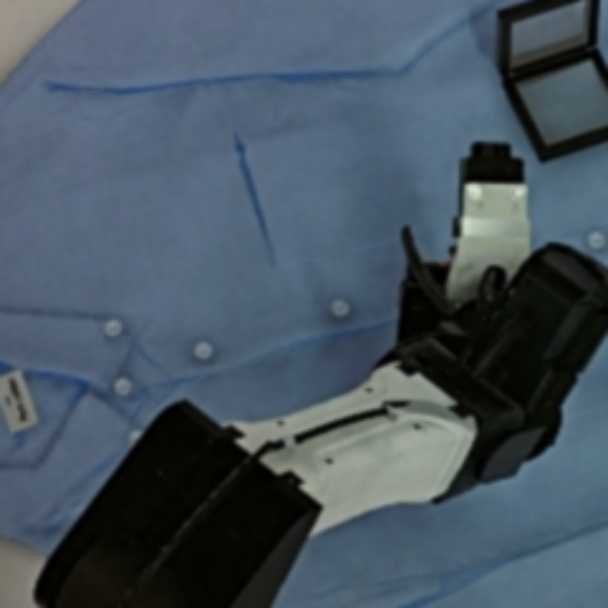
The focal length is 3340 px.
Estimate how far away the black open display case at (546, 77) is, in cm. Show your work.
Actual span ≈ 7.1 cm
Edges: (504, 92), (602, 59)
Span in pixels = √((602 - 504)² + (92 - 59)²) = 103 px
Depth = focal length · actual span / span in pixels = 3340 · 7.1 / 103 = 230.2 cm
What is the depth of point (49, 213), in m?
2.156
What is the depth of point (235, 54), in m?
2.217
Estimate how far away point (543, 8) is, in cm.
218.2
